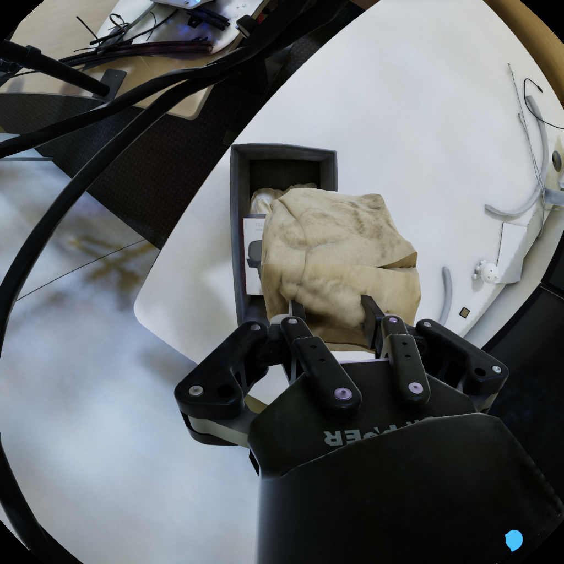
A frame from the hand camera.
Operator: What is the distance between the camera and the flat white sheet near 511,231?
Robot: 45.3 cm
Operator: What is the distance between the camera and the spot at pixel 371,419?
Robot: 6.7 cm
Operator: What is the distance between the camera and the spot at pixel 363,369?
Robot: 9.1 cm
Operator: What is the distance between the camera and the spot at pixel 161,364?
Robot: 72.5 cm
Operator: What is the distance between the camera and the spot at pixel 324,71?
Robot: 36.5 cm
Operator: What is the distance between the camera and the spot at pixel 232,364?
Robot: 9.4 cm
